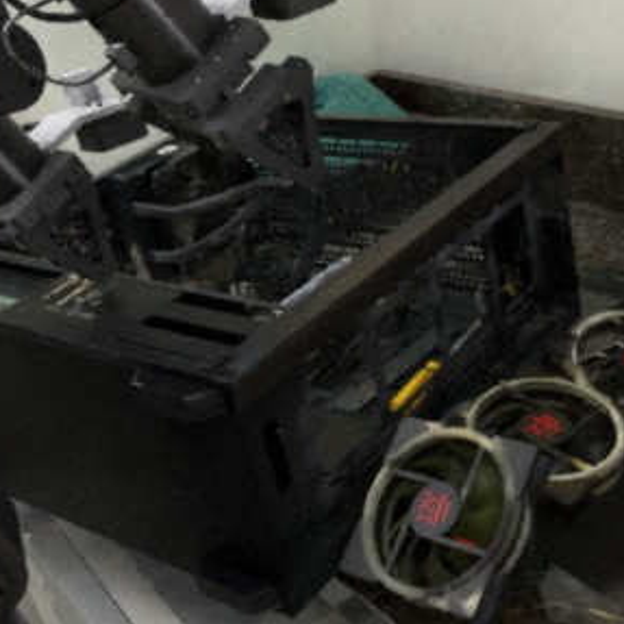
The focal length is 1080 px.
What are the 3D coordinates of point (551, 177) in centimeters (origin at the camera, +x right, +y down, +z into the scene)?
(21.4, -12.1, 96.0)

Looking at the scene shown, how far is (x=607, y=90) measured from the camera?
118.0 cm

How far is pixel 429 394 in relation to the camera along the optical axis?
879 mm

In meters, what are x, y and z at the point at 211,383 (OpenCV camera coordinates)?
(-0.061, 0.044, 0.662)

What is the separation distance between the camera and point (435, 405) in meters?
0.888

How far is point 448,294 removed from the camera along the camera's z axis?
1.080m

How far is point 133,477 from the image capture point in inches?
30.91

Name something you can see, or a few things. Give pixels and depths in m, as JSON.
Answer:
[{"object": "black pc case", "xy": [96, 398], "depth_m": 0.764}]

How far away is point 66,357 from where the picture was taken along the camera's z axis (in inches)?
30.05

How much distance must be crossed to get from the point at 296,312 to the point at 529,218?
333 millimetres

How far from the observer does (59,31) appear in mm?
1271

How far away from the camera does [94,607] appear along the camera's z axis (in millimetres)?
920

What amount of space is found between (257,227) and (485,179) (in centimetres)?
37.6
